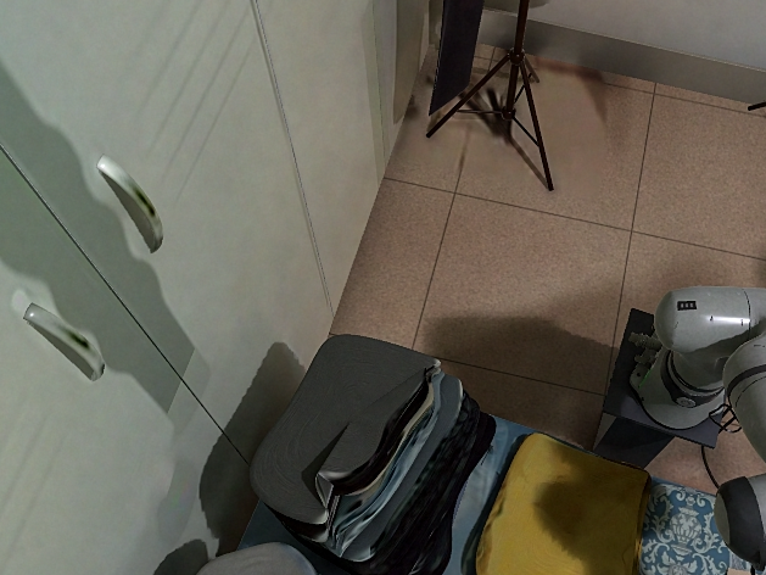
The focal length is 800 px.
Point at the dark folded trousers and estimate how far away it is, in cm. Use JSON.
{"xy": [385, 520], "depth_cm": 122.8}
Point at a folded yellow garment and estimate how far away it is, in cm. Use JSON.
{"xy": [549, 537], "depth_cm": 141.6}
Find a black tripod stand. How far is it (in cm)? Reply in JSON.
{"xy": [520, 63], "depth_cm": 204.6}
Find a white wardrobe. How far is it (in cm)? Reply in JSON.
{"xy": [326, 158], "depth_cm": 160.5}
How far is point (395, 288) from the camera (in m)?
2.129
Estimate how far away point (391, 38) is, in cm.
189.5
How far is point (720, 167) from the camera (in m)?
2.337
